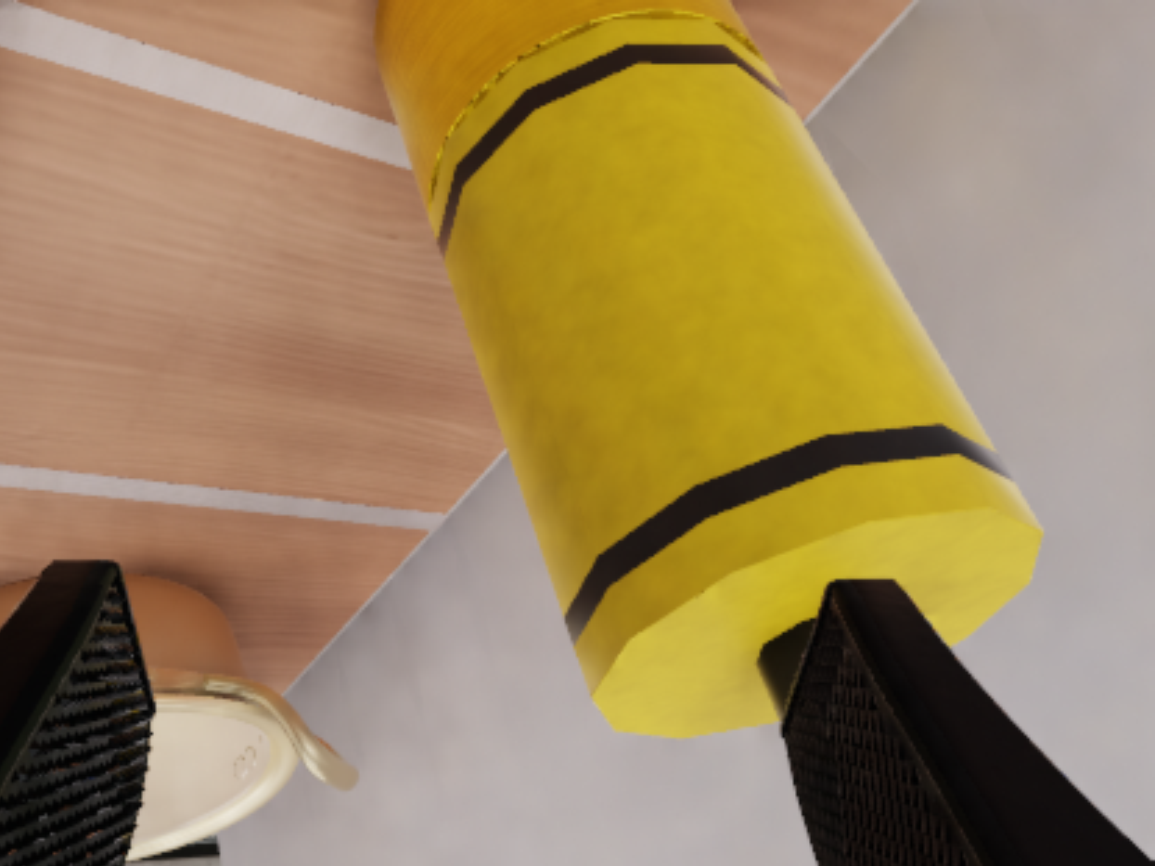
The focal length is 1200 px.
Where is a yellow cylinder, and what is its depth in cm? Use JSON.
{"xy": [658, 176], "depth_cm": 21.2}
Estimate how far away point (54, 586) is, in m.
0.10
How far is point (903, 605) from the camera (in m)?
0.10
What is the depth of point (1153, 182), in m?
0.27
